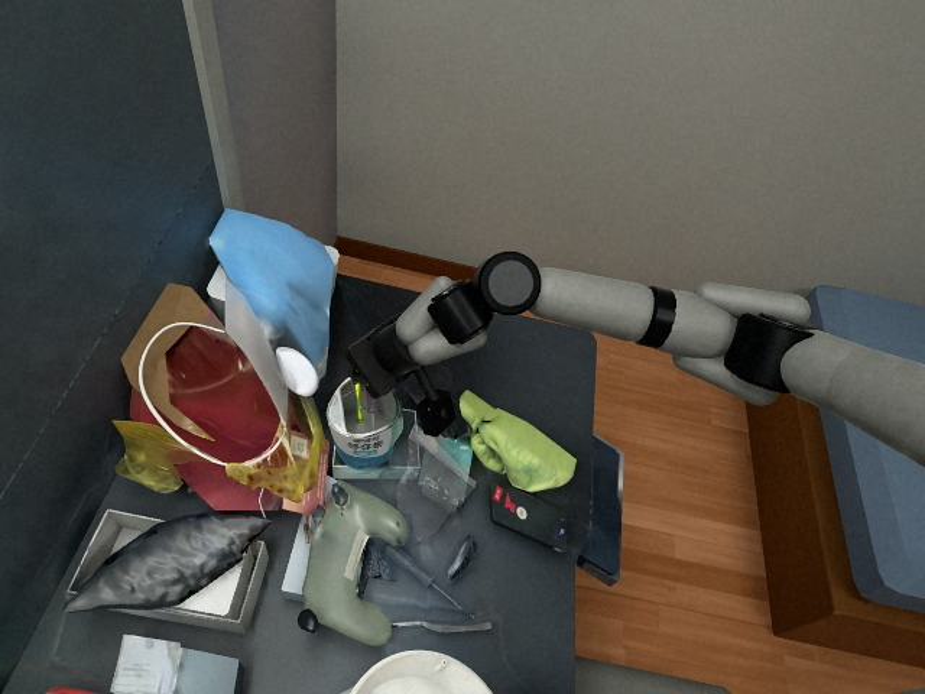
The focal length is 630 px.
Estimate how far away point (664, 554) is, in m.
1.703
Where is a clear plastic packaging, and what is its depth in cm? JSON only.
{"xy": [425, 490], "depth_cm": 85.3}
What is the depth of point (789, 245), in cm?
180.0
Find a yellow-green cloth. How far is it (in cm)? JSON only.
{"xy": [525, 472], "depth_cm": 92.4}
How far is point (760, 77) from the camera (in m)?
1.435
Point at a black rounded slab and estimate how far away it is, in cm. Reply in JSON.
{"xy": [549, 525], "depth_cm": 90.0}
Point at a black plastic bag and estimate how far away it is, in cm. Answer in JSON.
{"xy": [181, 545], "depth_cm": 74.2}
